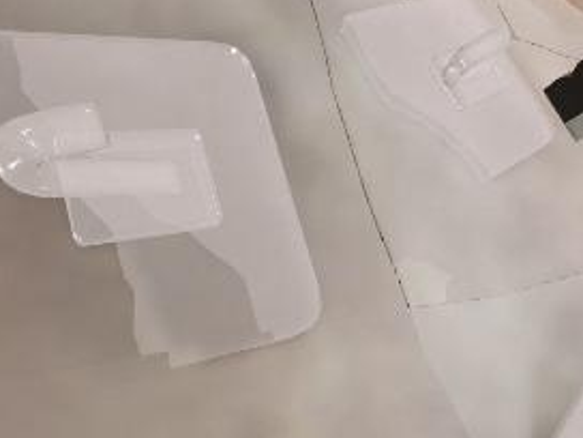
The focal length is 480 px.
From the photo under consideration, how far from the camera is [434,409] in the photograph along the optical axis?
85 mm

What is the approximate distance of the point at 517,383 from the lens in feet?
0.330

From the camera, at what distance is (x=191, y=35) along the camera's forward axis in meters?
0.108

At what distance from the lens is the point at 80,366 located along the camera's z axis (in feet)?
0.217

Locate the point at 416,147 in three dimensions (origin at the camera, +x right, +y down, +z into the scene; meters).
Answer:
(0.033, -0.017, 0.124)

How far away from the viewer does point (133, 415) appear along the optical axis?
0.217ft

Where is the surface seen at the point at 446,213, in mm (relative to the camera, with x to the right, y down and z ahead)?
(40, 0, 118)

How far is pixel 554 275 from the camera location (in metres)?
0.126

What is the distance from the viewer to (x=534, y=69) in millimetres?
184

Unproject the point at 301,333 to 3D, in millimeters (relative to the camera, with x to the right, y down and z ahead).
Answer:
(2, 21, 82)

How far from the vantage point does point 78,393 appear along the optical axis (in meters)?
0.064

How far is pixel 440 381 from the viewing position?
90 mm
